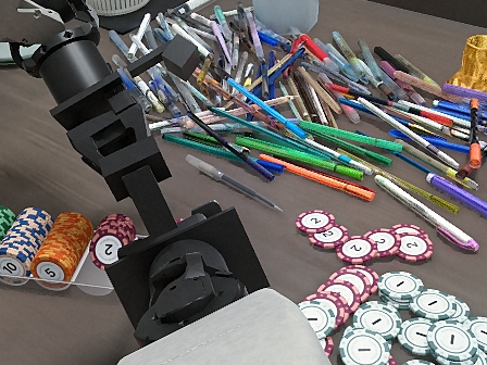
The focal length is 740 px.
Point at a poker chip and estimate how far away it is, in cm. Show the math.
Position in the image: (358, 279)
Opposite edges: (337, 271), (369, 294)
Apparent span = √((369 - 337)² + (294 - 271)²) = 39 px
Real span ≈ 3.6 cm
Depth = focal length · real span / apparent span = 740 · 3.6 / 39 = 68.3 cm
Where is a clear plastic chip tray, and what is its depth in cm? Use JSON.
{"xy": [91, 287], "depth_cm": 67.2}
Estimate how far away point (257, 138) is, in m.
0.891
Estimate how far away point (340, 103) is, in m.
0.945
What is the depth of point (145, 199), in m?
0.506
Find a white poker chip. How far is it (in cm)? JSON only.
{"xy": [446, 335], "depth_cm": 60.5}
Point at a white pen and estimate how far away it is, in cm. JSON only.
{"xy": [453, 235], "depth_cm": 72.1}
